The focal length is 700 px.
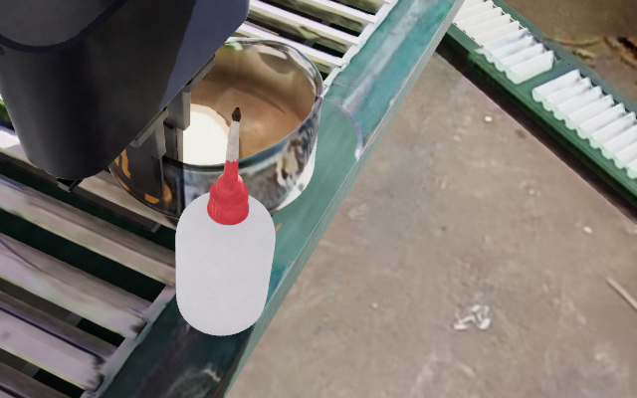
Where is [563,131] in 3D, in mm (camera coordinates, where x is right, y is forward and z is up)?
(676, 1926, 185)

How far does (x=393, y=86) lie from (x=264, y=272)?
283mm

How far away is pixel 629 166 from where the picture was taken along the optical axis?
1.870 meters

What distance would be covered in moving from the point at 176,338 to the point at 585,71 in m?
1.999

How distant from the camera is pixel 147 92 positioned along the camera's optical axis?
1.068ft

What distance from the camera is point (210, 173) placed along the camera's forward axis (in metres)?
0.420

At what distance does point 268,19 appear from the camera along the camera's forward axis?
68.5 cm

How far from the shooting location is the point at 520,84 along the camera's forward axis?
2.030 meters

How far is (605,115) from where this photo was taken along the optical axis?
2000 millimetres

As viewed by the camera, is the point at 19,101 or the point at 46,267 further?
the point at 46,267

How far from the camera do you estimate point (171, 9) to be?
0.308 m

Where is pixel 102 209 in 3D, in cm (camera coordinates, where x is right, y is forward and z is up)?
(-16.5, 53.4, -0.8)

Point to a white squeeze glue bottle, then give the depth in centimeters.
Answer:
(240, 284), 38.2 centimeters

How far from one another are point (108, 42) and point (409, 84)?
1.343 feet

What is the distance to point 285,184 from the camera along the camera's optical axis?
46.7 cm

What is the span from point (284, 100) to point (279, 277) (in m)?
0.152

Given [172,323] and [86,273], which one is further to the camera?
[86,273]
